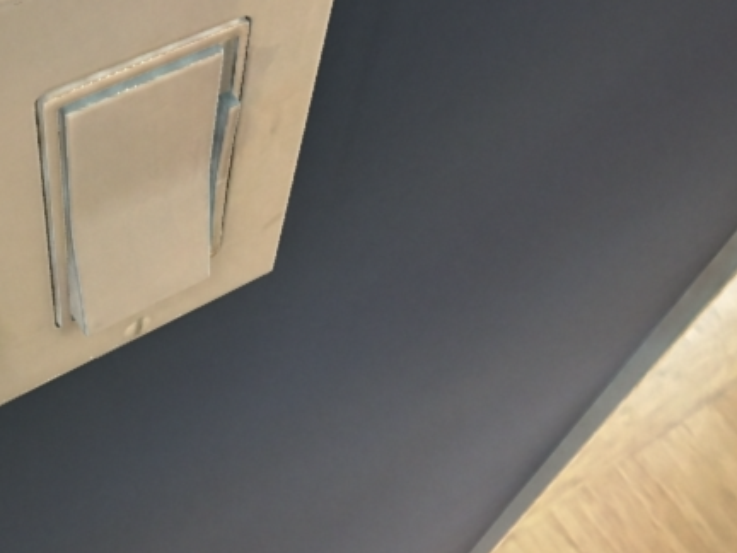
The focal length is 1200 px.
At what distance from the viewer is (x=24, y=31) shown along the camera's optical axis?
146 mm

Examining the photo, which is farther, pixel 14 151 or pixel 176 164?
pixel 176 164

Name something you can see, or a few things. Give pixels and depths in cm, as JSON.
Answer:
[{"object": "switch paddle", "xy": [125, 168], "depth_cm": 18.1}]

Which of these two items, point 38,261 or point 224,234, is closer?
point 38,261

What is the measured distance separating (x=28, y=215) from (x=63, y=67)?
0.103 ft

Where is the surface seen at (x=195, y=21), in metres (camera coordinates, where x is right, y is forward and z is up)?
(-0.024, 0.164, 0.035)

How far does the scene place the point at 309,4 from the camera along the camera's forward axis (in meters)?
0.178

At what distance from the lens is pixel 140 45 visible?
16.1 centimetres

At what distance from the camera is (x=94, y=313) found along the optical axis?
20.6cm

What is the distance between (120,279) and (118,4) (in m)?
0.063

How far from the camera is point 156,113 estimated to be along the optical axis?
0.174 meters

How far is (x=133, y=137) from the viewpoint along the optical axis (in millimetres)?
175

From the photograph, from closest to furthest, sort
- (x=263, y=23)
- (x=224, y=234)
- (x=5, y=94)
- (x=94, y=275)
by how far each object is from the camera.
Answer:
(x=5, y=94) < (x=263, y=23) < (x=94, y=275) < (x=224, y=234)

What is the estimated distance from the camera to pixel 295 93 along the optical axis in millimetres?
197

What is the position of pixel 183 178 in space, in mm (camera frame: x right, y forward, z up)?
(-30, 194, 16)

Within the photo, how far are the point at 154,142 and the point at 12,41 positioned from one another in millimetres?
36

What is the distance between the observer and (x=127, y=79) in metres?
0.165

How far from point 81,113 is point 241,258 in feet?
0.254
